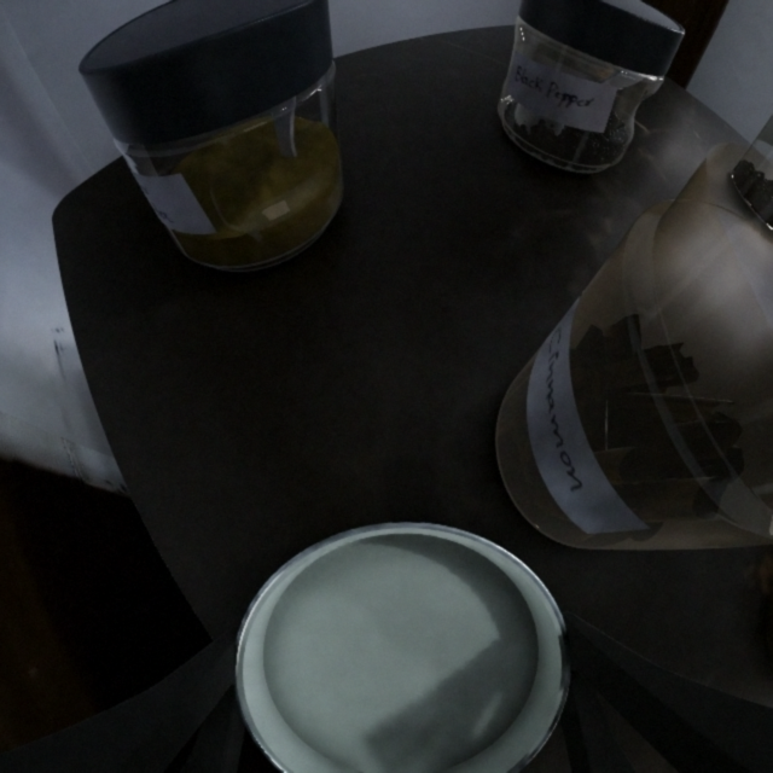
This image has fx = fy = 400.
> need to line up on the black pepper jar seen at 539,109, how much each way
No need to be exact.
right: 8 cm / up: 18 cm
> Along the approach direction, how far must the gripper still advance to reach the black pepper jar seen at 539,109? No need to be exact.
approximately 13 cm
